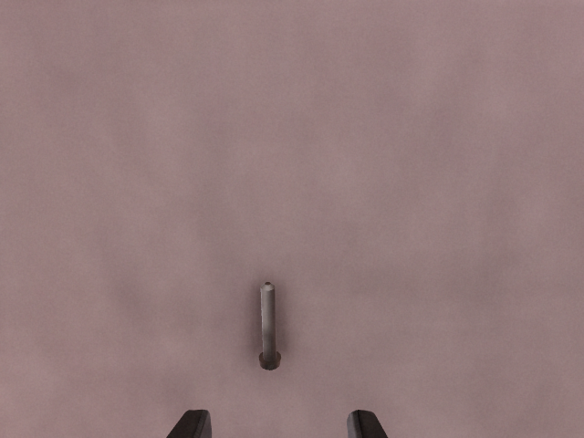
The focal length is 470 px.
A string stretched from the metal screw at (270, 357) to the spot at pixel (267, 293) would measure 2.1 cm.
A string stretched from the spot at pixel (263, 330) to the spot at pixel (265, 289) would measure 1.3 cm.
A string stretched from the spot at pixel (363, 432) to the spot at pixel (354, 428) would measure 0.2 cm.
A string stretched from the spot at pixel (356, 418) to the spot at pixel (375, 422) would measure 0.4 cm.
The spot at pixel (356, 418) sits 9.4 cm from the camera.
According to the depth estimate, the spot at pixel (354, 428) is 9.1 cm from the camera.
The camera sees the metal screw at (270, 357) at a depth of 13.0 cm.
